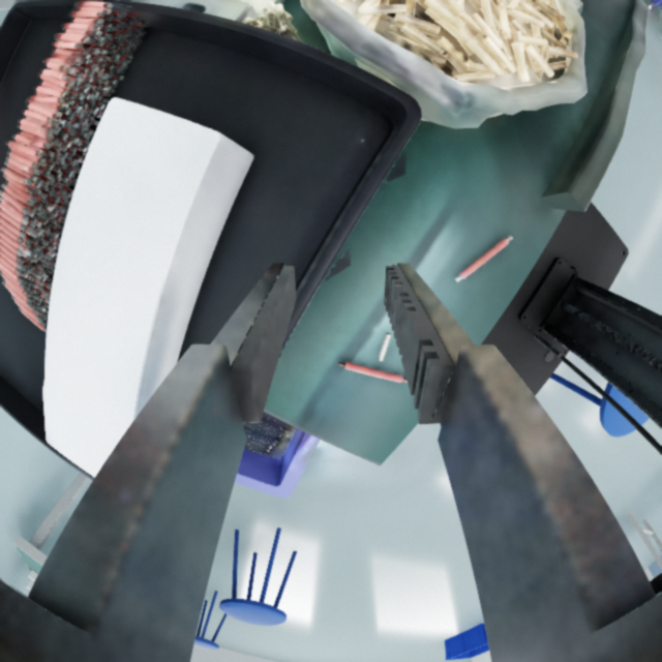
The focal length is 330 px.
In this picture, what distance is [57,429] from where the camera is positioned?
0.16 m

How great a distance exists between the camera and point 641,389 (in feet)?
1.13

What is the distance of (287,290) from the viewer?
3.23 inches

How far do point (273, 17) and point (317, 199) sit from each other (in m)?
0.12

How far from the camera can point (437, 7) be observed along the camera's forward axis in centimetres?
9.0

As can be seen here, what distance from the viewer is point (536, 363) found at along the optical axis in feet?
2.26

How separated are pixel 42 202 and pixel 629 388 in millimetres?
679

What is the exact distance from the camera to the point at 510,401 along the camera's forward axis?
0.109ft

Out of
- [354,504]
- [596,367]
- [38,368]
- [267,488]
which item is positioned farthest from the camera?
[354,504]

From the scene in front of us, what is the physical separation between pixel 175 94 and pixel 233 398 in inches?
7.36

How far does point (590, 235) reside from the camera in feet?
1.86

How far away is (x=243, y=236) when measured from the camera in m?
0.17

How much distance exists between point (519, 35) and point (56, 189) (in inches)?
10.84

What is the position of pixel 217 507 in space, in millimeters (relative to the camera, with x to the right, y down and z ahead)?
(-15, 24, 38)

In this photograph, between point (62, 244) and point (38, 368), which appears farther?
point (38, 368)

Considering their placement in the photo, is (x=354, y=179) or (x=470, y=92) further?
(x=354, y=179)

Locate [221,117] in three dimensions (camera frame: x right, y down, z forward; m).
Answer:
(-0.059, -0.116, 0.146)
